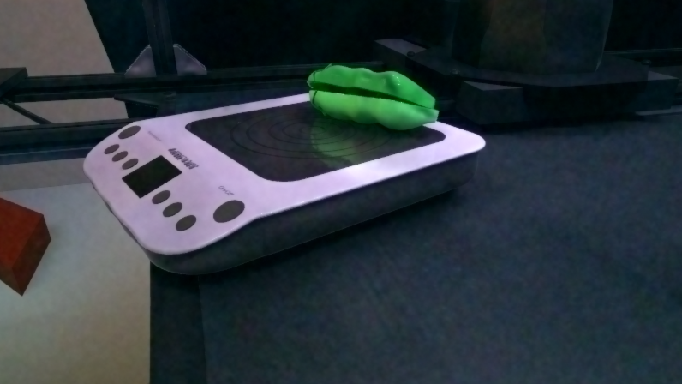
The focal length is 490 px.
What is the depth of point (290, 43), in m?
0.525
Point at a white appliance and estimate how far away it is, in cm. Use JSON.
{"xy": [192, 215], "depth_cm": 19.6}
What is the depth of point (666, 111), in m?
0.461
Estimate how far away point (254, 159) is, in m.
0.238
